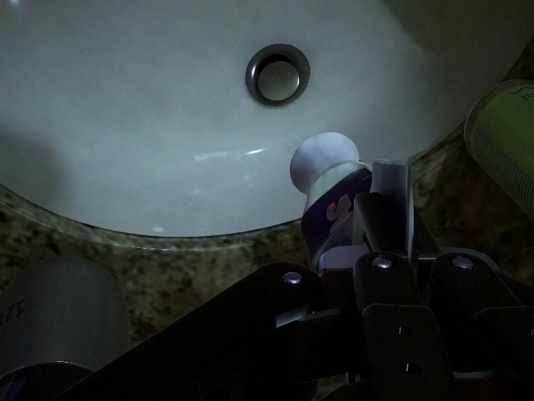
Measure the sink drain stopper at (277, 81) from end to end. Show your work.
Real size: about 3.6 cm
Opposite edges: (271, 99), (285, 61)
Size in pixels = sqrt((285 - 271)^2 + (99 - 61)^2) = 40 px
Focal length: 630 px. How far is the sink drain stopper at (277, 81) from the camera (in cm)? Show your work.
Depth = focal length * real size / size in pixels = 630 * 3.6 / 40 = 56.7 cm
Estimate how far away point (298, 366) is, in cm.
12.2
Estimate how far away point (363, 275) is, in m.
0.121
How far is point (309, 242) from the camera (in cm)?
23.6
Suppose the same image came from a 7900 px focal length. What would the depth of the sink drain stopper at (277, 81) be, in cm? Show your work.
Depth = focal length * real size / size in pixels = 7900 * 3.6 / 40 = 711.0 cm
